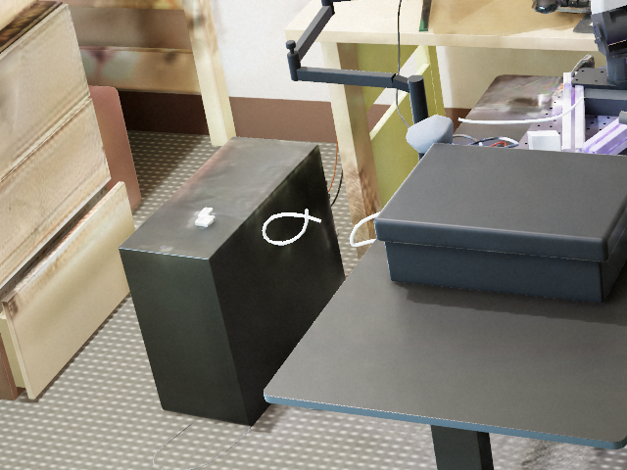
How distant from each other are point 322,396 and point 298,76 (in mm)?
790

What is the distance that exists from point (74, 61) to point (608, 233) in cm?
193.0

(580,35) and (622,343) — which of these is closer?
(622,343)

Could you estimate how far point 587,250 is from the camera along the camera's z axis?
2.80 meters

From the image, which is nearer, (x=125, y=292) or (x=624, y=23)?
(x=624, y=23)

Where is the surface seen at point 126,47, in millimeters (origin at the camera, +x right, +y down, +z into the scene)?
(-566, -569, 5287)

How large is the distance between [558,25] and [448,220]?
102.2 cm

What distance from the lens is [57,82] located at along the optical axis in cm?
428.4

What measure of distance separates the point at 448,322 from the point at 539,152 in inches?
14.99

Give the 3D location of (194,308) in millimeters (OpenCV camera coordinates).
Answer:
(-265, 165, 3886)

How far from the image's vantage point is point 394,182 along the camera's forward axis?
14.987 feet

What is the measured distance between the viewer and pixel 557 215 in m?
2.87

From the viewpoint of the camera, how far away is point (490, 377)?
9.000ft

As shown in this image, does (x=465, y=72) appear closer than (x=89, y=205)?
No

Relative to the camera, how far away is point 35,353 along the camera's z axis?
4.22m

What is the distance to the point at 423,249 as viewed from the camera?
296.9 cm

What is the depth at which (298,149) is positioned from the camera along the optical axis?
4.15 m
